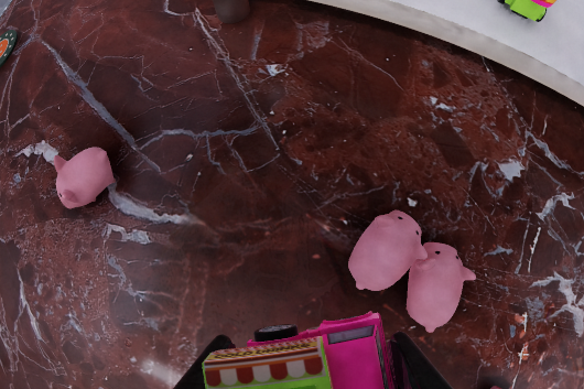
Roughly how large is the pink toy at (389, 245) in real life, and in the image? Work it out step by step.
Real size ~ 4.4 cm
Endpoints: (352, 276), (417, 224)
Apparent size = sqrt((417 - 352)**2 + (276 - 224)**2) = 83 px
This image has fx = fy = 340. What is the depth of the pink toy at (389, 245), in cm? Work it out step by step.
Depth = focal length * real size / apparent size = 340 * 4.4 / 83 = 18.0 cm
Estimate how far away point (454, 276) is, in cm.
16.7
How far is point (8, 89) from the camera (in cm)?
19.5
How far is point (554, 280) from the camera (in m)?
0.20
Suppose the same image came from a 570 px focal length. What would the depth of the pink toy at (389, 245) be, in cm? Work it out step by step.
Depth = focal length * real size / apparent size = 570 * 4.4 / 83 = 30.2 cm
